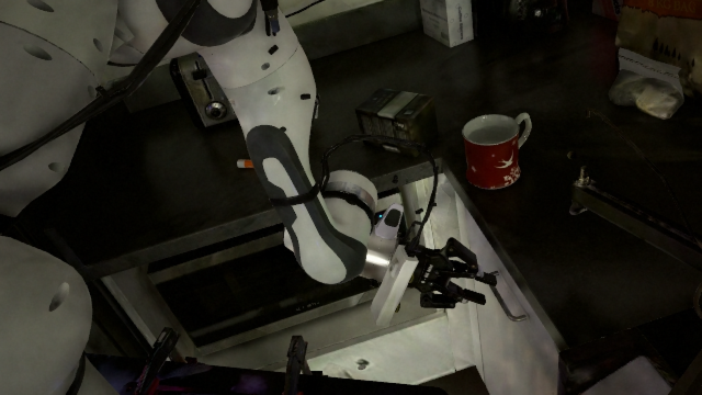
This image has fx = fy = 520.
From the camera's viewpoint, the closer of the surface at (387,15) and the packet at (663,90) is the packet at (663,90).
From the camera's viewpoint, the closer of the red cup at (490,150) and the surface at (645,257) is the surface at (645,257).
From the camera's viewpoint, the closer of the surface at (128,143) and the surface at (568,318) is the surface at (568,318).
